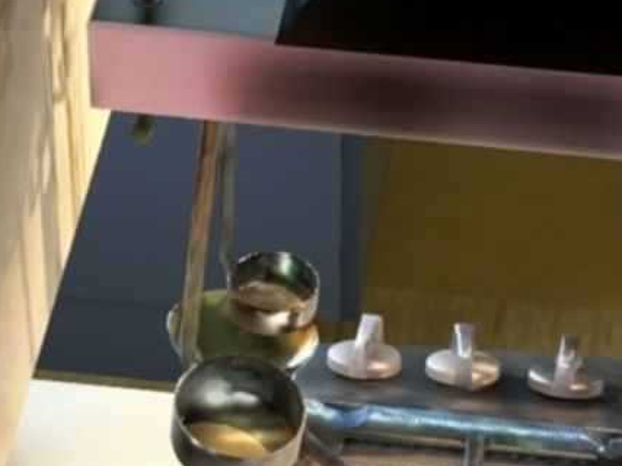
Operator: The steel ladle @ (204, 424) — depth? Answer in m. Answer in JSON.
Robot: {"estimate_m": 2.20}
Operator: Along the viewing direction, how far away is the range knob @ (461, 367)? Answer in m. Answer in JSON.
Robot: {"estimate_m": 2.76}
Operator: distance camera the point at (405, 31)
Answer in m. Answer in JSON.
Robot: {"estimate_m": 1.76}
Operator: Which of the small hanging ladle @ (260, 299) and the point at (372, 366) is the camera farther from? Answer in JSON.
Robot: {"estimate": "point at (372, 366)"}
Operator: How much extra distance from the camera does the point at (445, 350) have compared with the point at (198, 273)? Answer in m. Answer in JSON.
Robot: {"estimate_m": 0.66}
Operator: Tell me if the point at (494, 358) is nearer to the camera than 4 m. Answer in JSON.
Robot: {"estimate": true}
